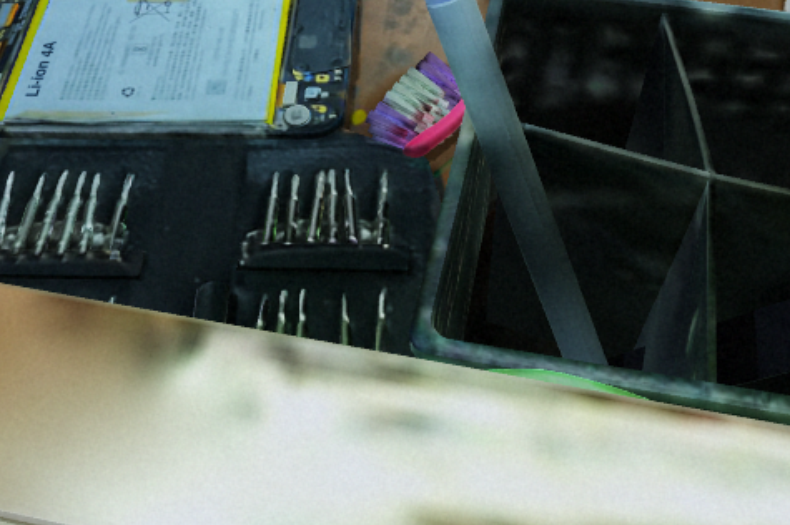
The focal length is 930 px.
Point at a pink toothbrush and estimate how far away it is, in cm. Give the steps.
Pixel: (406, 98)
Opposite edges: (394, 86), (445, 137)
Span in pixels = √((445 − 394)² + (137 − 86)²) = 72 px
Physical span ≈ 2.2 cm
Depth = focal length × physical span ÷ span in pixels = 930 × 2.2 ÷ 72 = 28.4 cm
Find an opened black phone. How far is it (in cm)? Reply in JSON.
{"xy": [7, 50], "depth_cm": 29.7}
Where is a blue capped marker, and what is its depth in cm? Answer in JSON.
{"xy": [566, 294], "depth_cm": 18.3}
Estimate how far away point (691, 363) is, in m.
0.156
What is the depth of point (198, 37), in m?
0.299
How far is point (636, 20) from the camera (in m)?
0.191
